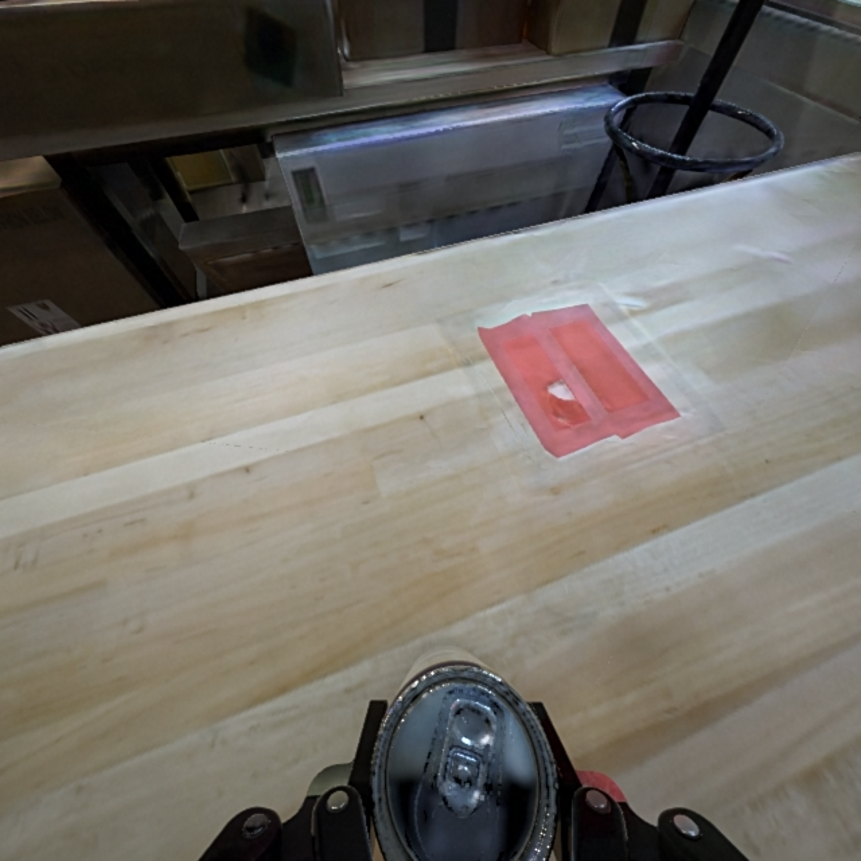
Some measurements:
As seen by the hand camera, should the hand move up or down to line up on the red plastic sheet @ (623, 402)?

up

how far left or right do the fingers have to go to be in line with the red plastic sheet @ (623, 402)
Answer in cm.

right by 16.7 cm

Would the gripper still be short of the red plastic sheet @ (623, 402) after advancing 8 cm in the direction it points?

yes

